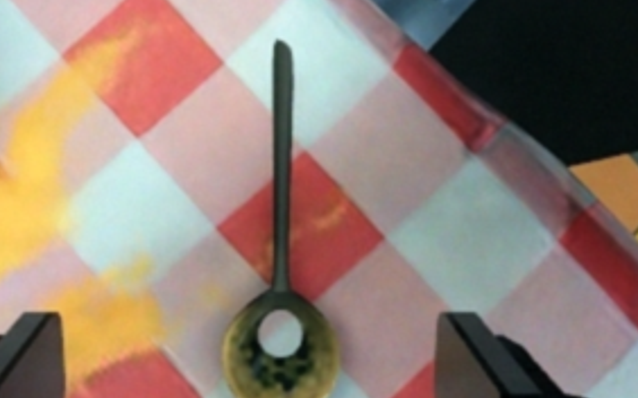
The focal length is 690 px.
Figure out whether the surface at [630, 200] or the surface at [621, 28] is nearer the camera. the surface at [621, 28]
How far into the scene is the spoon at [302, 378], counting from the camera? roughly 22.9 centimetres
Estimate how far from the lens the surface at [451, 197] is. roughly 23.8 centimetres
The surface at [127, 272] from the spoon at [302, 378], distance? roughly 6.7 centimetres
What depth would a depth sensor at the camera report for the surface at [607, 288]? roughly 24.2 centimetres
